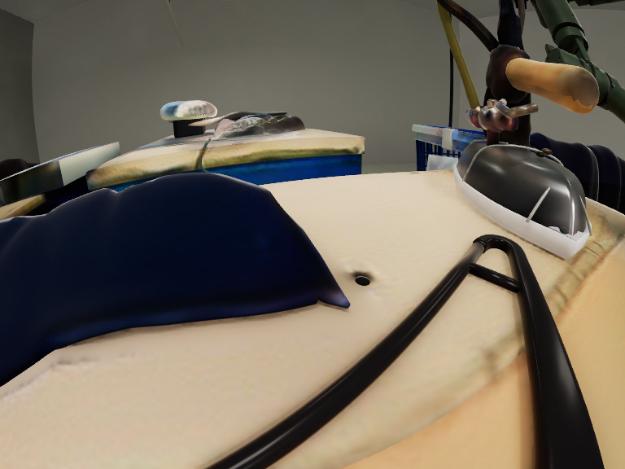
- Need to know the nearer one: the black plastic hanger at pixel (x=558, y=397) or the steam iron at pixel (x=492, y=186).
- Pretty sure it's the black plastic hanger.
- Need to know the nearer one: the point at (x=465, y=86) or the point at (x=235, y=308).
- Pretty sure it's the point at (x=235, y=308).
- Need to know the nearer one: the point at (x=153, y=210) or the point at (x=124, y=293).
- Pretty sure it's the point at (x=124, y=293).
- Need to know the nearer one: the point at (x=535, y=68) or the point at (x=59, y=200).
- Pretty sure it's the point at (x=535, y=68).
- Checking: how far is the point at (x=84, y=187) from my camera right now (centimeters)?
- Roughly 80.3 cm.
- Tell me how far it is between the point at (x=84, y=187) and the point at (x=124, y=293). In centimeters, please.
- My estimate is 108.3 cm.
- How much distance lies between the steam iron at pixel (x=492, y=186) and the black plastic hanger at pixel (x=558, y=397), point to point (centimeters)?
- About 17.9 cm, straight-line.
